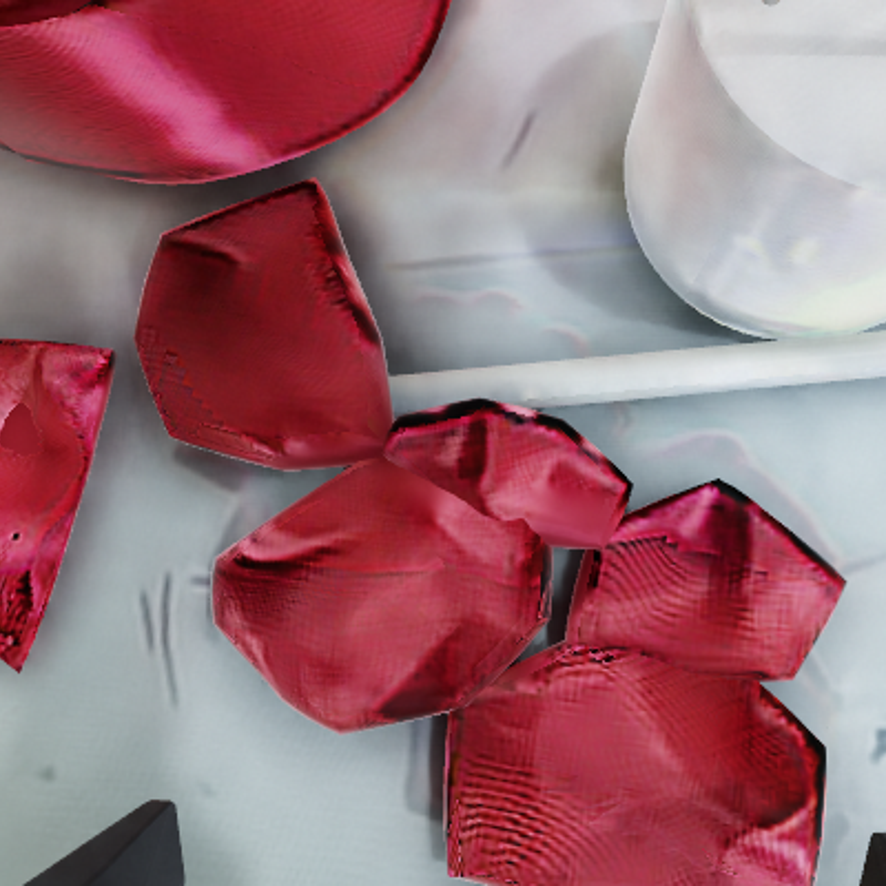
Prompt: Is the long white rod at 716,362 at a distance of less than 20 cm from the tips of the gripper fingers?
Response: yes

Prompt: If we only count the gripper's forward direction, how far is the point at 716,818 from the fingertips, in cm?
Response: 2.1 cm

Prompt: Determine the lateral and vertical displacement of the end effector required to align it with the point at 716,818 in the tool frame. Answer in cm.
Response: right 2.9 cm / down 1.3 cm

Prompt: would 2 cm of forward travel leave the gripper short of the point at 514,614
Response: yes

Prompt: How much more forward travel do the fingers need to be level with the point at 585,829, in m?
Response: 0.020 m

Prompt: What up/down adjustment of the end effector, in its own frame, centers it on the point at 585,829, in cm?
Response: down 1.5 cm

